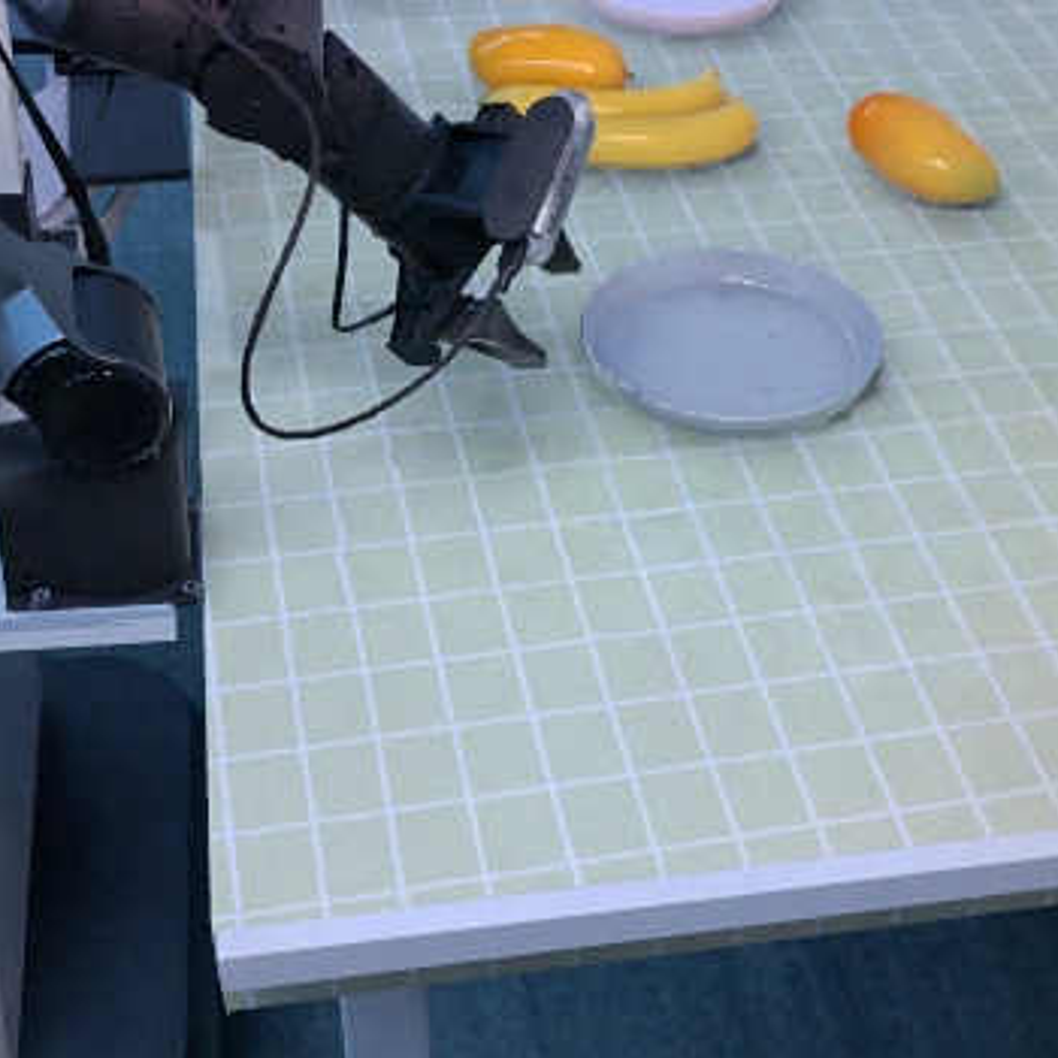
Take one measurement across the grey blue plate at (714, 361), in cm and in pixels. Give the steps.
Physical size: about 18.3 cm
Edge pixels: (584, 343), (881, 343)
Size in the image = 881 - 584 = 297 px
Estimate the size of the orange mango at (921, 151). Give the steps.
Physical size: about 11.2 cm
Edge pixels: (861, 99), (978, 200)
Size in the image = sqrt((978 - 861)^2 + (200 - 99)^2) = 155 px
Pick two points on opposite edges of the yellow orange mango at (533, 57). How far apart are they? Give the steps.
Physical size: about 11.4 cm
Edge pixels: (469, 57), (625, 57)
Size in the image = 625 - 469 = 156 px
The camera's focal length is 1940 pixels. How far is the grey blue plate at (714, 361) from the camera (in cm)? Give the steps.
Depth = focal length * physical size / size in the image = 1940 * 18.3 / 297 = 119.5 cm
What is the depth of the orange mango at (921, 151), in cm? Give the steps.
Depth = focal length * physical size / size in the image = 1940 * 11.2 / 155 = 140.2 cm
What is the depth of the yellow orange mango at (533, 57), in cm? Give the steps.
Depth = focal length * physical size / size in the image = 1940 * 11.4 / 156 = 141.8 cm
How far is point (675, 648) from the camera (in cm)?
100.1
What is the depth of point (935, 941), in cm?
180.6
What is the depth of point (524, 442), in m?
1.123
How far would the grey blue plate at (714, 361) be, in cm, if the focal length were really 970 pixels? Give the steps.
Depth = focal length * physical size / size in the image = 970 * 18.3 / 297 = 59.8 cm
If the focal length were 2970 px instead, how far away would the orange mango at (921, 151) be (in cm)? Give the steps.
Depth = focal length * physical size / size in the image = 2970 * 11.2 / 155 = 214.6 cm
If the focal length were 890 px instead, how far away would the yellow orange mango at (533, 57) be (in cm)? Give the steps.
Depth = focal length * physical size / size in the image = 890 * 11.4 / 156 = 65.0 cm
